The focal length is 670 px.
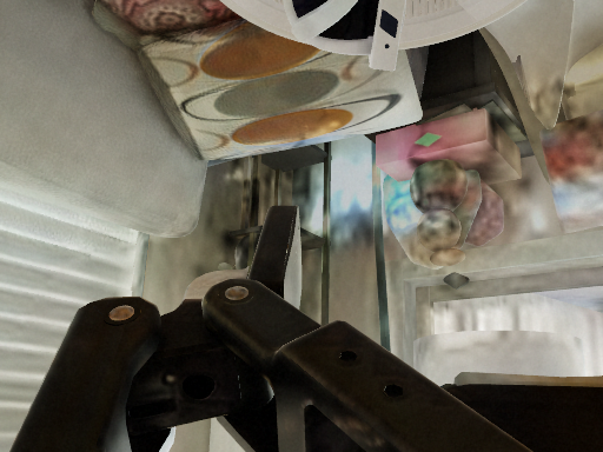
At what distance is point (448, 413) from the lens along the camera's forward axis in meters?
0.079

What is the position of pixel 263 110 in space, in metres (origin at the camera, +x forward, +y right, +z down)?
(1.277, -0.073, -0.221)

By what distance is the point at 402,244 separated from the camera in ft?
5.482

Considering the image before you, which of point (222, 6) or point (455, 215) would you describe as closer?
point (222, 6)

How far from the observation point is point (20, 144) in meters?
1.165

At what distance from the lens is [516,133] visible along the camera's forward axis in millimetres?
1605

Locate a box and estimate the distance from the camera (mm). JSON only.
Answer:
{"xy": [486, 152], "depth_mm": 1528}

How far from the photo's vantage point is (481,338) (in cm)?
127.6

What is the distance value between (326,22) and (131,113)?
1166 millimetres

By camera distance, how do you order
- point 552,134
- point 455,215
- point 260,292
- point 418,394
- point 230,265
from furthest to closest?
point 230,265, point 455,215, point 552,134, point 260,292, point 418,394

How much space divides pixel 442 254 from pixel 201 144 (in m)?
0.582

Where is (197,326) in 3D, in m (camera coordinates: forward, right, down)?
(0.116, -0.018, 0.017)

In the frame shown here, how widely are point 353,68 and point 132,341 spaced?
1.145 m

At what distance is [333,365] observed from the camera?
0.289 ft

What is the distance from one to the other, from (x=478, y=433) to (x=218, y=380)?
51mm

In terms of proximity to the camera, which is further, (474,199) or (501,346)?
(474,199)

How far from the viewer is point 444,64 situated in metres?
1.553

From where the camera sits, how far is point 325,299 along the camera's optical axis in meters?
1.863
